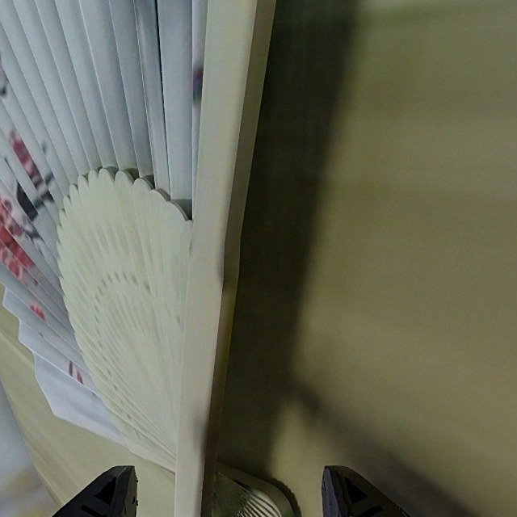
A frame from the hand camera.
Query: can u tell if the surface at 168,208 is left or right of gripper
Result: left
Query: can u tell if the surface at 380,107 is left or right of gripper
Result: right
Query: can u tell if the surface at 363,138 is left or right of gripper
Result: right
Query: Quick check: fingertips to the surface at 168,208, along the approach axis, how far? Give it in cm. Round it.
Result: 2 cm
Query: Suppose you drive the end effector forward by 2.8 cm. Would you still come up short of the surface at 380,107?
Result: no
